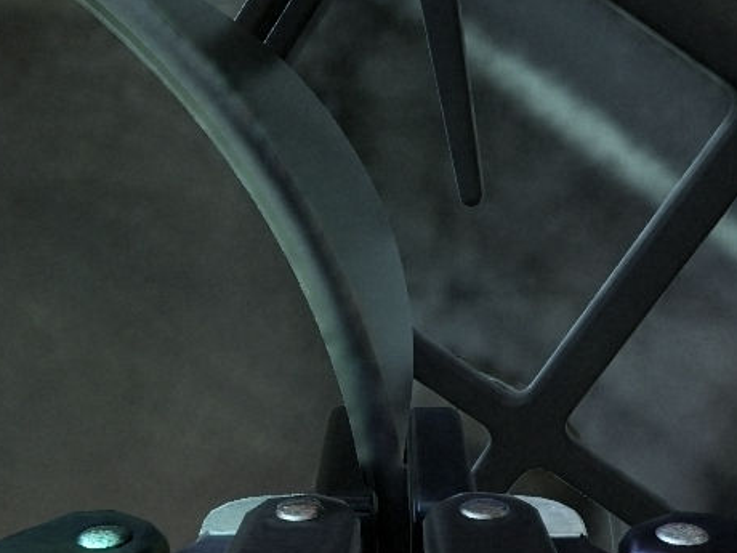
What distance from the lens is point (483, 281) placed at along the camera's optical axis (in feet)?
1.17

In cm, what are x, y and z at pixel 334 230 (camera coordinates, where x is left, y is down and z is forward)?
(0.5, -0.6, 15.6)

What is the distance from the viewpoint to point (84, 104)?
22.7cm

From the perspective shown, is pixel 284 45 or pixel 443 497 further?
pixel 284 45

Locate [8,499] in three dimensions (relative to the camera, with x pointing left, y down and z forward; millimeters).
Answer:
(75, 46, 246)

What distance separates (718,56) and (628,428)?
13.6 centimetres

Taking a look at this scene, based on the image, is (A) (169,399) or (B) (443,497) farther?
(A) (169,399)

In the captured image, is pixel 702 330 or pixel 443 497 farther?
pixel 702 330

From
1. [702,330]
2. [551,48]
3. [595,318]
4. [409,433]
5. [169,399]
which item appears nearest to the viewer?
[409,433]

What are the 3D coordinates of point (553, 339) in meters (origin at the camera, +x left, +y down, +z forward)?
(-0.056, 0.019, 0.358)

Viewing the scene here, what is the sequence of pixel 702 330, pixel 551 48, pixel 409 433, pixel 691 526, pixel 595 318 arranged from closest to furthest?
pixel 691 526, pixel 409 433, pixel 595 318, pixel 551 48, pixel 702 330

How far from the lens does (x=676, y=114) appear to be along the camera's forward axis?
317 mm

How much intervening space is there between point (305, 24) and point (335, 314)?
173 millimetres

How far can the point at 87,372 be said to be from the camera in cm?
23.8

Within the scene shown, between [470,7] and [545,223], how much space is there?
67mm

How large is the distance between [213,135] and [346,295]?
0.02 m

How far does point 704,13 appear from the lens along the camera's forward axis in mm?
265

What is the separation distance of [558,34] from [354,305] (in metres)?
0.21

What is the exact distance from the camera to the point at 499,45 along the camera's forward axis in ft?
1.11

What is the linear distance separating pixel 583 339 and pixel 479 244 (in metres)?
0.08

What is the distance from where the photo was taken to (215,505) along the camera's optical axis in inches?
9.44

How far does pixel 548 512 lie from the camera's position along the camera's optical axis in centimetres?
13.0

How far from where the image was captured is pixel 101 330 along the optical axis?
0.24 meters
